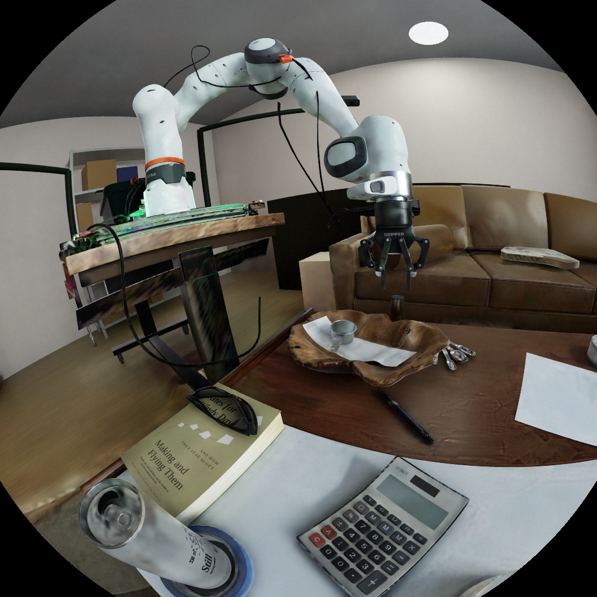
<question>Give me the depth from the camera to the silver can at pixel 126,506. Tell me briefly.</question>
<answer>Roughly 76 millimetres.</answer>
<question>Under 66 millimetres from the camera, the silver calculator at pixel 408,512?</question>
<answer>No</answer>
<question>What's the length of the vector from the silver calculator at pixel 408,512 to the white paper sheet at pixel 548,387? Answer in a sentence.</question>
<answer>I get 344 millimetres.</answer>
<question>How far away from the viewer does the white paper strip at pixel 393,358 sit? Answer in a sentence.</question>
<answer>The camera is 395 millimetres from the white paper strip at pixel 393,358.</answer>
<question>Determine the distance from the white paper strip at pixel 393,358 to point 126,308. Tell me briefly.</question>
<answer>Best guess: 524 millimetres.</answer>
